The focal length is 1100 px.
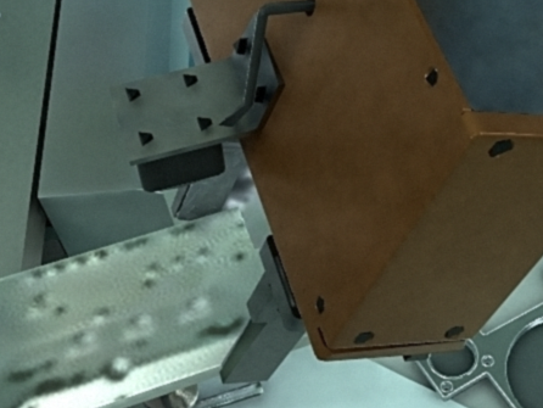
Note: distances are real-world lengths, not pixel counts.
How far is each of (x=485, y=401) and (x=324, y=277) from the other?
45.2 cm

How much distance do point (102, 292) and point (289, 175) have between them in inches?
4.79

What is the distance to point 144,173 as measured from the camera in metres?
0.30

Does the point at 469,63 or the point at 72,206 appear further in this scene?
the point at 72,206

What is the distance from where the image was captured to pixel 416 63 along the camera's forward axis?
0.23 metres

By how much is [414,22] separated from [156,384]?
17.3 cm

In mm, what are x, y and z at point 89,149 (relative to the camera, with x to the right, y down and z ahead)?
(-85, -26, 522)

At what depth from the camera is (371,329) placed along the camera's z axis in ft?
0.86

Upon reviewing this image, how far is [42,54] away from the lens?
1.842 feet

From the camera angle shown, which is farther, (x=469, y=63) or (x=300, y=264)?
(x=300, y=264)

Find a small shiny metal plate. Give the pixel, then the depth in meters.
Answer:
(156,303), 0.374 meters

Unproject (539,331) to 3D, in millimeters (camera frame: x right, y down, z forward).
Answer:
(174, 83, 706)

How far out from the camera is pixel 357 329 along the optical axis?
25.9 cm

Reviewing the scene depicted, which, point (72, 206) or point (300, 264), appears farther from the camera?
point (72, 206)

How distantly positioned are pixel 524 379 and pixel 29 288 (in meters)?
0.40

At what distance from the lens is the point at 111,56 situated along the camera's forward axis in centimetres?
55.4

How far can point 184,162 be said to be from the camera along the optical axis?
11.75 inches

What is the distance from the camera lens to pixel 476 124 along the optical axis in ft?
0.70
